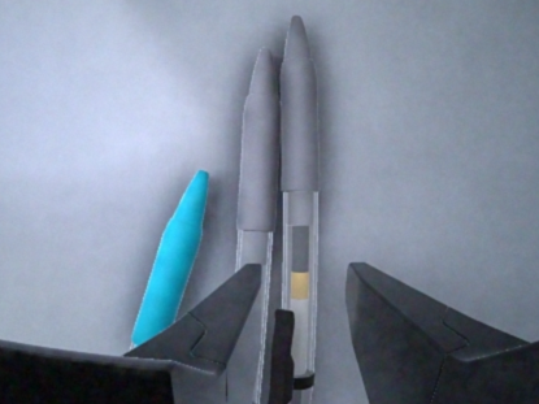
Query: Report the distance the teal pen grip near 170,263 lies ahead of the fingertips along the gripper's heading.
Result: 1.5 cm
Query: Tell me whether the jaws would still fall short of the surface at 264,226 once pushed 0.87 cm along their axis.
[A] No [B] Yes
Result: B
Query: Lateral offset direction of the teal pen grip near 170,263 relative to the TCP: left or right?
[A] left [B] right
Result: A
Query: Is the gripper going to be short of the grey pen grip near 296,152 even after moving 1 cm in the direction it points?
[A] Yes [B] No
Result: A
